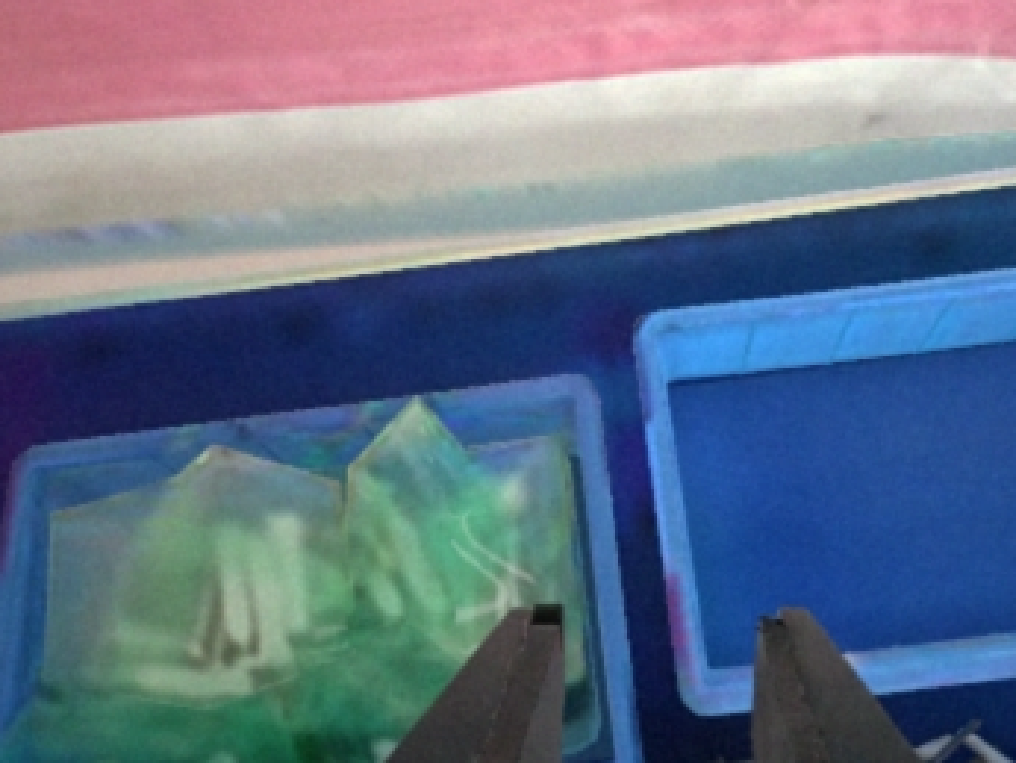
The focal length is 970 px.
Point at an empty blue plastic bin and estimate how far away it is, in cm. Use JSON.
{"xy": [920, 484], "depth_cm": 28.2}
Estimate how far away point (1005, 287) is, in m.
0.26
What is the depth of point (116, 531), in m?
0.23
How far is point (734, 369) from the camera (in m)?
0.29
